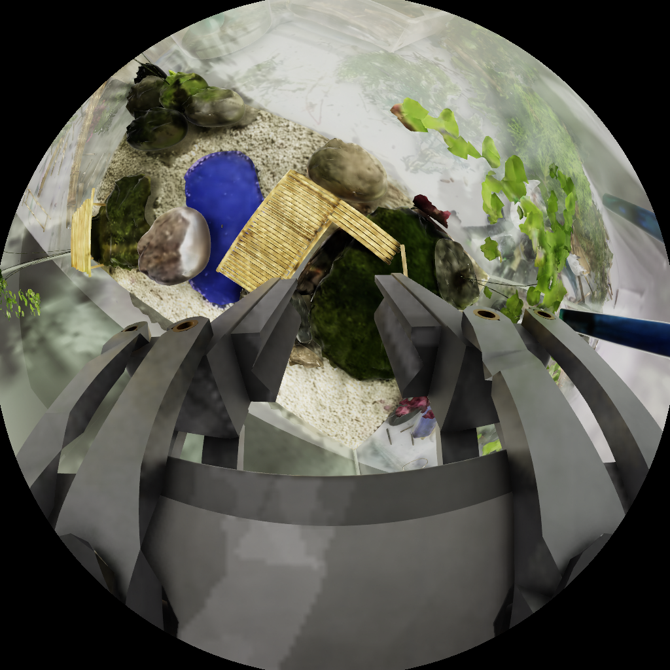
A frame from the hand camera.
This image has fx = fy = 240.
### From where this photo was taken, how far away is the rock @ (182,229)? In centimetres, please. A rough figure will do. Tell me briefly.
The depth is 16 centimeters.

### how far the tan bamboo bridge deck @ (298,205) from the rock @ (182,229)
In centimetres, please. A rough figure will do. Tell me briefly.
Close to 10 centimeters.

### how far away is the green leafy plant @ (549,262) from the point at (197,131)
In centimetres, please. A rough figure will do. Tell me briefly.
Roughly 30 centimeters in a straight line.

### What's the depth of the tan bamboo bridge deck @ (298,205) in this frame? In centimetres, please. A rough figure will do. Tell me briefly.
It's about 16 centimeters away.

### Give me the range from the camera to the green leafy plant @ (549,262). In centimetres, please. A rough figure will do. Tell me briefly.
I'd estimate 6 centimeters.

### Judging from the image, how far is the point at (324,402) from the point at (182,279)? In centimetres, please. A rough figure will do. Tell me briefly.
Approximately 18 centimeters.

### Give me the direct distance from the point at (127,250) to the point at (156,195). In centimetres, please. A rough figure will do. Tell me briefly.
I'd say 7 centimeters.

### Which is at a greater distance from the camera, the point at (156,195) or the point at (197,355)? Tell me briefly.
The farther one is the point at (156,195).

